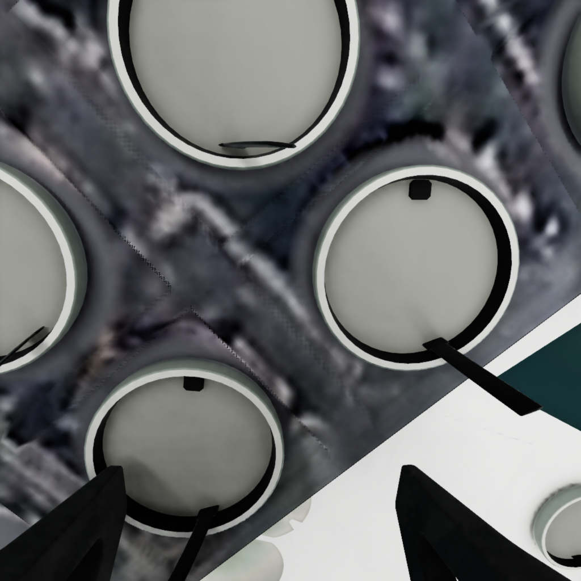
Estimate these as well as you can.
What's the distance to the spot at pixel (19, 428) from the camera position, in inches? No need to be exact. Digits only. 4
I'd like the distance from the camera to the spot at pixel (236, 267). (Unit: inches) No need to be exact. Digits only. 4
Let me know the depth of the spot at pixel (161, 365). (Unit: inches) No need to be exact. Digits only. 4
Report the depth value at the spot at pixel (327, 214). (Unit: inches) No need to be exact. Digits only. 4
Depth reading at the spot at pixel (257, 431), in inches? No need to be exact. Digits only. 4
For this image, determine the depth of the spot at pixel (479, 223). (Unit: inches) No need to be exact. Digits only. 4
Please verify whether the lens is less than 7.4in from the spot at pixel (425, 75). yes
